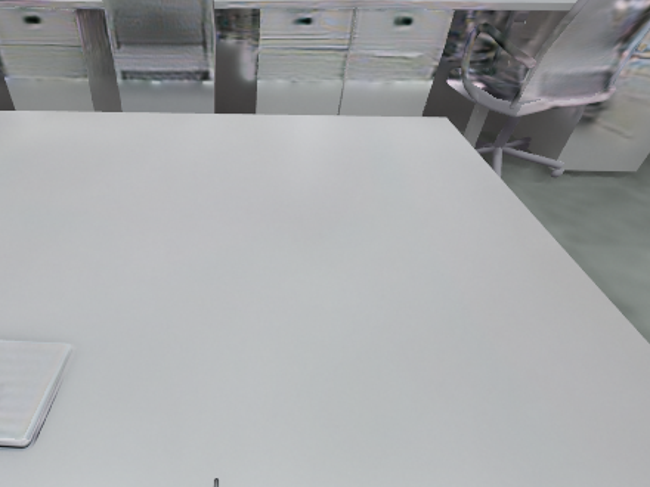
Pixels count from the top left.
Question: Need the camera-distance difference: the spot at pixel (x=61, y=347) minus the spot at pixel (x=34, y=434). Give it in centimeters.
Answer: The spot at pixel (x=61, y=347) is 5.0 centimeters farther back.

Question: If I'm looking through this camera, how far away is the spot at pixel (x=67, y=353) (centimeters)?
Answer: I'd say 26.6 centimeters.

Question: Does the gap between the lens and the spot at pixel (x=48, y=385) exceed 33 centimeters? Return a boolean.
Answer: False

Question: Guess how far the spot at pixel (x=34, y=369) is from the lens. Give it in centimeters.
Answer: Roughly 24.8 centimeters from the viewpoint.

